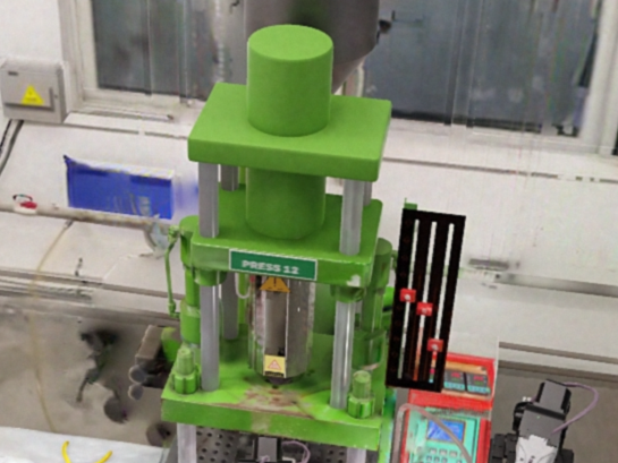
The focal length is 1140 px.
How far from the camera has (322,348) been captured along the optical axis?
245.9 cm

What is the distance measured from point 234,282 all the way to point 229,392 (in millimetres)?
231

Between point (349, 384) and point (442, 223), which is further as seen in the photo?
point (349, 384)

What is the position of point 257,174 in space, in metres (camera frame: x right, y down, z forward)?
(-0.093, -0.103, 2.064)

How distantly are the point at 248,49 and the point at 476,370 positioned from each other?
0.990 m

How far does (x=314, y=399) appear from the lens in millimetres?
2322

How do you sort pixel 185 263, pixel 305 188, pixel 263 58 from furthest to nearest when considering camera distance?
1. pixel 185 263
2. pixel 305 188
3. pixel 263 58

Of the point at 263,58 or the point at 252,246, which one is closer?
the point at 263,58

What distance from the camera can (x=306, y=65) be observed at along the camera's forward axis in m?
1.927

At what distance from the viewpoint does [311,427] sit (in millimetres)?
2286

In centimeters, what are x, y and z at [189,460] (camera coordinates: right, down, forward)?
(-25.5, 49.0, 243.0)

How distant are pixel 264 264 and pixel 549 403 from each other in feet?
1.866

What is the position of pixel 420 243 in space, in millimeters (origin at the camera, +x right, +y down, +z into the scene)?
(199, 22, 2039)

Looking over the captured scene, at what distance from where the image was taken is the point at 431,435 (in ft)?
8.344

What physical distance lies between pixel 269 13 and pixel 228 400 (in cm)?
78.1

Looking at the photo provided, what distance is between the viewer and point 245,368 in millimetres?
2393

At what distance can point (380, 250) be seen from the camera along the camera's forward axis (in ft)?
7.135

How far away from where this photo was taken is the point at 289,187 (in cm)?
205.5

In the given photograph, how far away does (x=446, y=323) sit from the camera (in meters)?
2.127

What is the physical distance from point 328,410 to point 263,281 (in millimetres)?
315

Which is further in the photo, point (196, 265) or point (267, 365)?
point (267, 365)

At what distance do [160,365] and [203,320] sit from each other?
0.466m

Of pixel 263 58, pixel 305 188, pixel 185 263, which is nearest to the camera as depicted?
pixel 263 58
